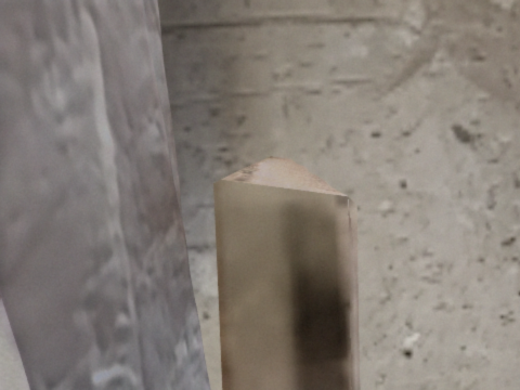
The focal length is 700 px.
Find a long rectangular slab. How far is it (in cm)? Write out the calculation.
Position in the image: (274, 332)
Edges: (217, 274), (357, 272)
Apparent size = sqrt((357 - 217)**2 + (274 - 272)**2) = 140 px
Real size ~ 1.1 cm
Distance from the camera = focal length * real size / apparent size = 700 * 1.1 / 140 = 5.5 cm
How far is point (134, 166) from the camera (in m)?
0.207
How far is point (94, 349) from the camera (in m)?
0.184
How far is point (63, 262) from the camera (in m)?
0.169
